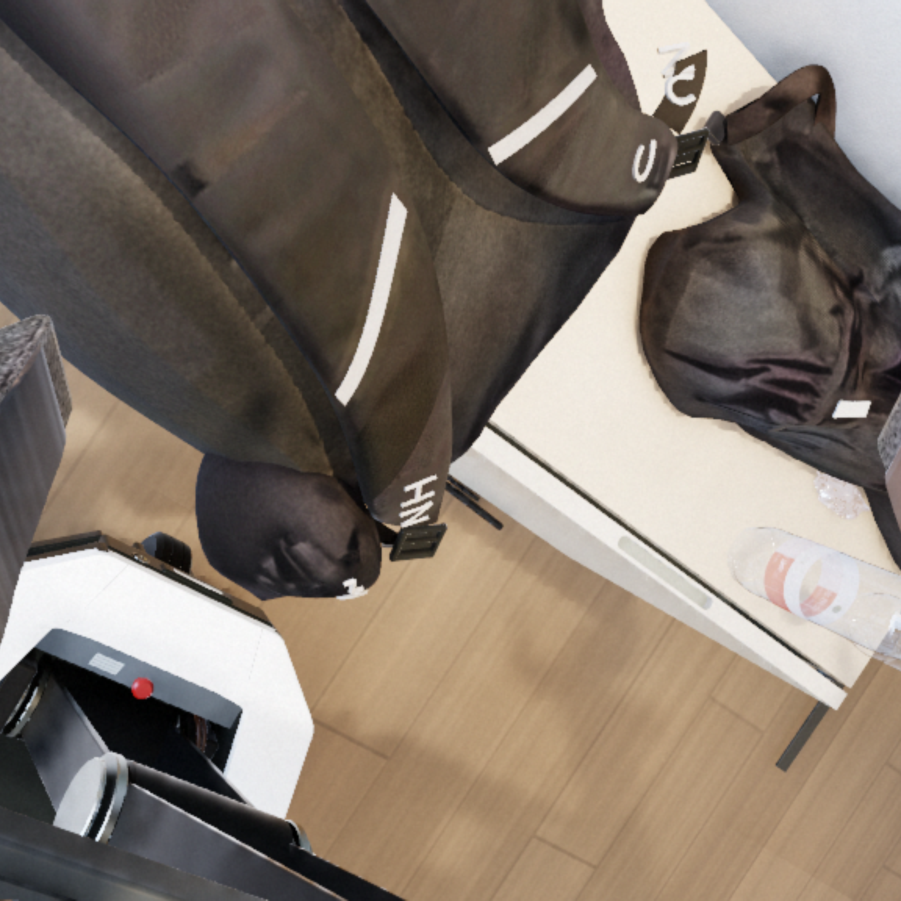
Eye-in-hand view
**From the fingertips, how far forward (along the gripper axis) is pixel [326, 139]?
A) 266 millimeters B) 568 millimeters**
A)

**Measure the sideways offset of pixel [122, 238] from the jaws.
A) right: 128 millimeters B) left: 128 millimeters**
B)

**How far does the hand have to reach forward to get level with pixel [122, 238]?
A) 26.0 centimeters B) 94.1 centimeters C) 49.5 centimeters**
A)

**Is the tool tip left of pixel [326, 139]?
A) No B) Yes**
A)

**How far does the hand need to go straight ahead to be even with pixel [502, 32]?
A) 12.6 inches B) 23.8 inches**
A)

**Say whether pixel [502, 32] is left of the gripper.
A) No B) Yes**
A)

